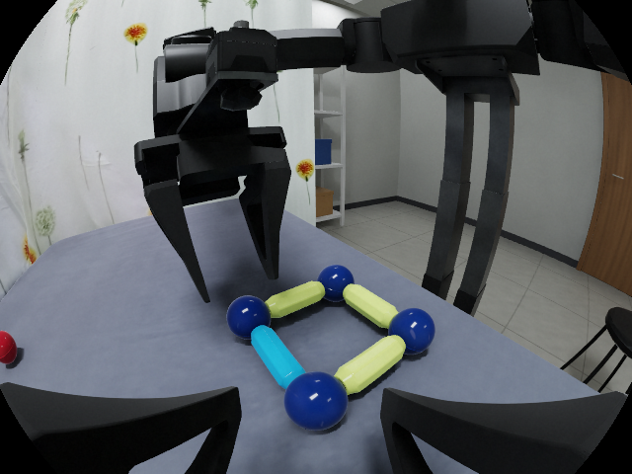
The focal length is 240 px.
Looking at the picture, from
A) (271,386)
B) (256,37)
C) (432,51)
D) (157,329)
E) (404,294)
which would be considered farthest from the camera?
(432,51)

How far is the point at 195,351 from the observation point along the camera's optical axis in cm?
15.6

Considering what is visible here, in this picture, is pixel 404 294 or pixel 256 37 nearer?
pixel 256 37

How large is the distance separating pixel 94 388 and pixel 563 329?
75.82 inches

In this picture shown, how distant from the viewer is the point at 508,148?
0.315m

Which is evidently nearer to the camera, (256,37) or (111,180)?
(256,37)

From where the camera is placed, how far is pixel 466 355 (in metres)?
0.144

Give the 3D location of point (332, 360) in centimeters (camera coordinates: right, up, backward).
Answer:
(1.1, -8.7, -15.5)

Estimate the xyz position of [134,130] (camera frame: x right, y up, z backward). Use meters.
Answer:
(-0.441, 0.258, -0.432)

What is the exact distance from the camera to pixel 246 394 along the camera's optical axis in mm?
127

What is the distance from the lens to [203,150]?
0.125 metres

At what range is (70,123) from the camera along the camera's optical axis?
31.2cm

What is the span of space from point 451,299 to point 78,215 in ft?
5.889

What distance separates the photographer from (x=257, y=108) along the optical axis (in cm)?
57.6

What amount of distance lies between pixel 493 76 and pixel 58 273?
2.725ft

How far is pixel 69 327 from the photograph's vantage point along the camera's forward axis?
14.5 cm

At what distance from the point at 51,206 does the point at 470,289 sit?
3.500ft
